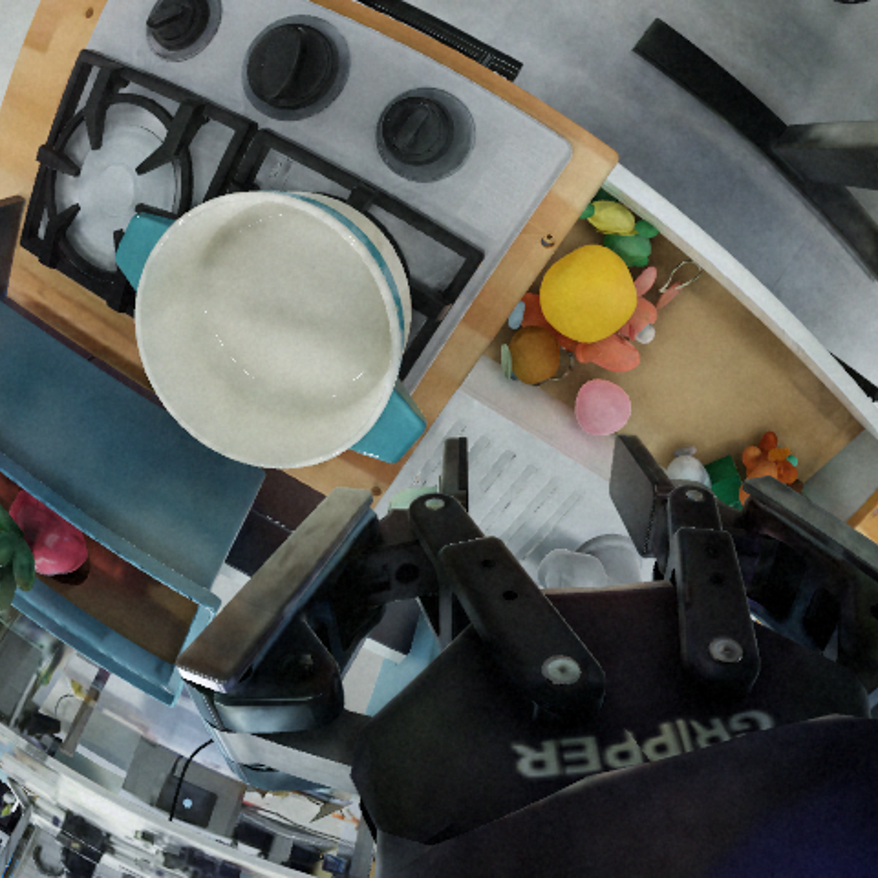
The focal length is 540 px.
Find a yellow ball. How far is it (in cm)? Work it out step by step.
Pixel: (586, 299)
Endpoints: (567, 254), (608, 336)
Size in pixels = √((608 - 567)² + (336 - 254)²) = 92 px
Real size ≈ 5.9 cm
Distance = focal length × real size / size in pixels = 540 × 5.9 / 92 = 34.6 cm
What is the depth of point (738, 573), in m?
0.09
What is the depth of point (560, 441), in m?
0.35
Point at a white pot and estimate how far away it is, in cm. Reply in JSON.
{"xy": [322, 299], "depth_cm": 25.9}
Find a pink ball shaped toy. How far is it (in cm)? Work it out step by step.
Pixel: (610, 410)
Endpoints: (576, 406), (631, 406)
Size in pixels = 631 - 576 = 55 px
Real size ≈ 4.0 cm
Distance = focal length × real size / size in pixels = 540 × 4.0 / 55 = 39.3 cm
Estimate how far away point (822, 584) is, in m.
0.09
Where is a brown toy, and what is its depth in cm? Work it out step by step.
Pixel: (535, 346)
Endpoints: (501, 354), (559, 354)
Size in pixels = 559 - 501 = 58 px
Real size ≈ 4.1 cm
Distance = focal length × real size / size in pixels = 540 × 4.1 / 58 = 38.2 cm
